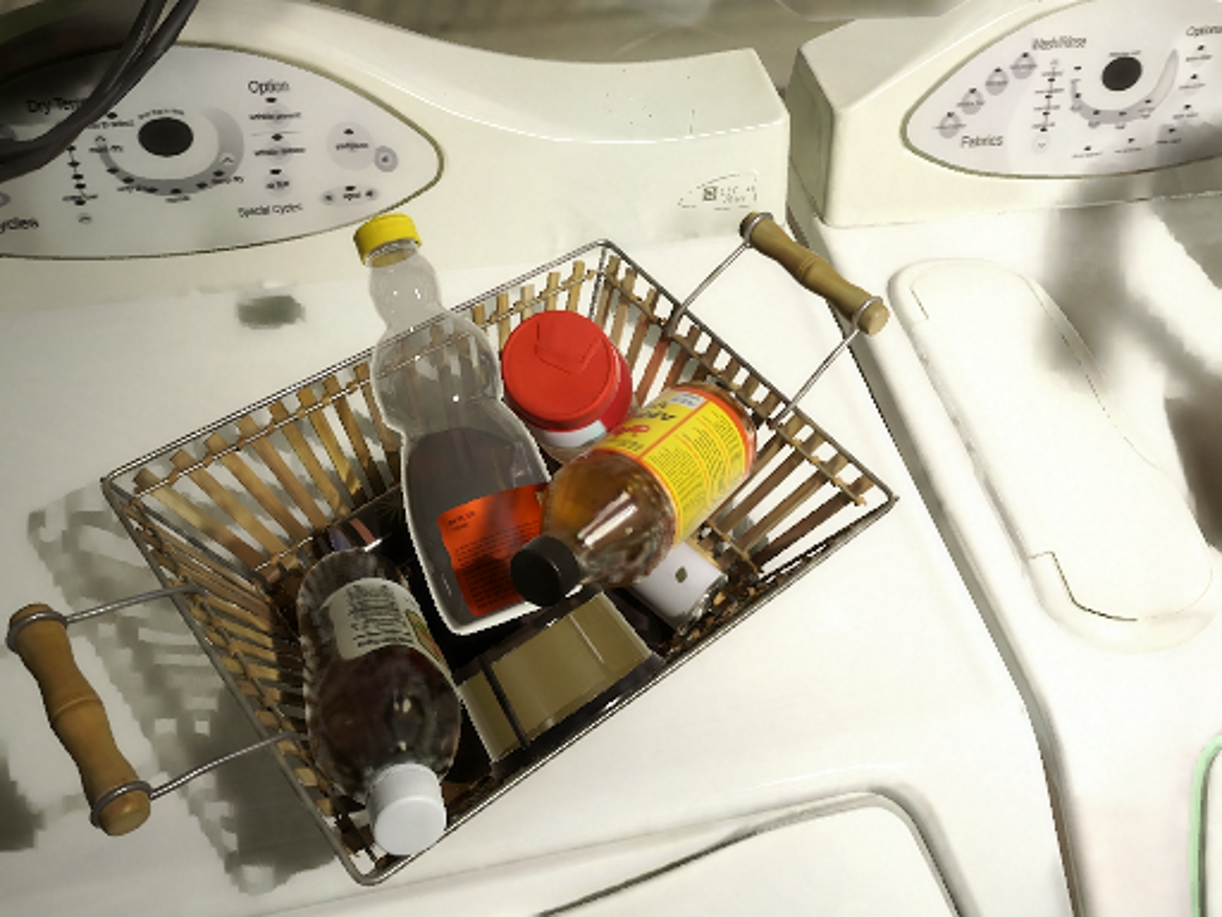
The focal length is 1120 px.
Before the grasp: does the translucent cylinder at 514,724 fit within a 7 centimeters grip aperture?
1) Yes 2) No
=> 1) Yes
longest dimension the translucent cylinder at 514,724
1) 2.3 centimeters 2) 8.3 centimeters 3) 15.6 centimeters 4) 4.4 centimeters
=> 2) 8.3 centimeters
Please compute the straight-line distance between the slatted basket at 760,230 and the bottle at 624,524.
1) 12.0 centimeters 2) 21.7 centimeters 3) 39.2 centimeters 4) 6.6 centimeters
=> 2) 21.7 centimeters
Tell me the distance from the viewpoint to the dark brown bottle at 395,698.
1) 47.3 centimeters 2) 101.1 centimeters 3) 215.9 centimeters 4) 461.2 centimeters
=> 1) 47.3 centimeters
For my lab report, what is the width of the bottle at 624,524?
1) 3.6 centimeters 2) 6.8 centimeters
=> 2) 6.8 centimeters
